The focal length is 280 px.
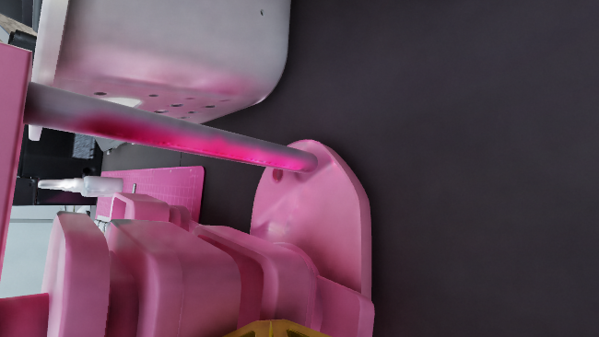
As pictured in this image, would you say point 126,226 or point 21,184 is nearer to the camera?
point 126,226

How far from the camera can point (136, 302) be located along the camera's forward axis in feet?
0.219

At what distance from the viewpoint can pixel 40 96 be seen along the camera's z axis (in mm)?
60

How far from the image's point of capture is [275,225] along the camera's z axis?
0.502 feet

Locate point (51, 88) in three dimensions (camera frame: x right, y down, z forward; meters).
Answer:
(-0.064, -0.020, 0.063)

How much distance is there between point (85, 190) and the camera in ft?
1.233

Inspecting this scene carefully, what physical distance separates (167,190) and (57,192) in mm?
396

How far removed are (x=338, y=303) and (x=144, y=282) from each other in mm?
74

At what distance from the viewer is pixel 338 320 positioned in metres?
0.111

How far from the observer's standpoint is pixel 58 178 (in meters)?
0.498

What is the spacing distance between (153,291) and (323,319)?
0.248ft

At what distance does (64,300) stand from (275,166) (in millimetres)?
85

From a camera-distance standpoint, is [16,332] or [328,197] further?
[328,197]

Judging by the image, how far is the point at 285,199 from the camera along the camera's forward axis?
15.0 centimetres

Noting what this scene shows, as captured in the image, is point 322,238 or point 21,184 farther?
point 21,184

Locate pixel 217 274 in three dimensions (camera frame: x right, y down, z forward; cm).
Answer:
(-2.3, 2.9, 7.3)

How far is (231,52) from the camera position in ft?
0.479
